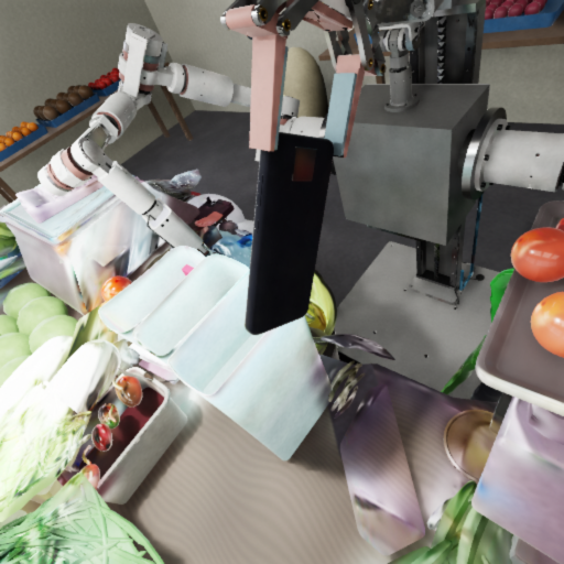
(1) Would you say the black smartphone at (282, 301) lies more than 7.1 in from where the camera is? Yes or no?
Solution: yes
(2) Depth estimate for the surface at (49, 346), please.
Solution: around 25.4 in
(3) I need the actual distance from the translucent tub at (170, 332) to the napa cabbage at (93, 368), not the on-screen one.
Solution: around 8.2 in
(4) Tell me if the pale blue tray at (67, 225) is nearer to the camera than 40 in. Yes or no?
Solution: yes
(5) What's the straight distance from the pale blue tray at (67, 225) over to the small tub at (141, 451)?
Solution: around 16.5 in
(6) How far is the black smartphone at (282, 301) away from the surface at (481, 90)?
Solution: around 24.9 in
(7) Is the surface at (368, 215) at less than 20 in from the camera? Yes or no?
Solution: no
